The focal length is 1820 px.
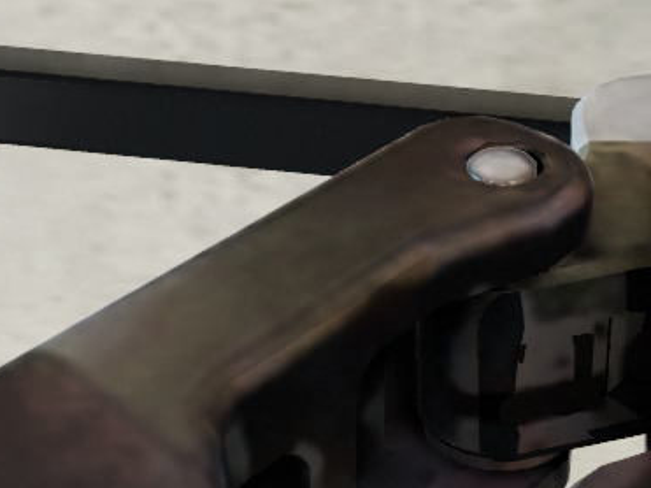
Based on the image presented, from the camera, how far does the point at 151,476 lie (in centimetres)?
9.3

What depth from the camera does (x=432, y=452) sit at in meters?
0.131

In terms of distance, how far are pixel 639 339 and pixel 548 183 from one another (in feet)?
0.046

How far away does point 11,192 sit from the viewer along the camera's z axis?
1.074 m

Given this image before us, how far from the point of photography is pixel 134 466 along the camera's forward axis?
0.307ft

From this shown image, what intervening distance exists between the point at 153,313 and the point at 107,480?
0.015 metres

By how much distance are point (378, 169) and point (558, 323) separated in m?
0.016

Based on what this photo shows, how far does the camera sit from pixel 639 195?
5.00 inches

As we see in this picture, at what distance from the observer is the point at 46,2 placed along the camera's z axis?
3.379 ft

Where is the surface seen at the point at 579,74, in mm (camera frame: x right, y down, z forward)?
(136, -91, 973)

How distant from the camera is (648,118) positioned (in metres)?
0.137

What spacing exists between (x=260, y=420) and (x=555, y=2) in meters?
0.880

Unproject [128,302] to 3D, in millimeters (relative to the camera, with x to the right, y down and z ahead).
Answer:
(-11, 3, 107)

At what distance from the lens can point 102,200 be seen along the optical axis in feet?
3.486

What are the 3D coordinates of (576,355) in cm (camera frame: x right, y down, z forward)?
(1.7, 0.8, 12.3)

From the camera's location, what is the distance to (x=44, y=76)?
22.6 centimetres

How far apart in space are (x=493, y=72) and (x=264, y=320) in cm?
88.9
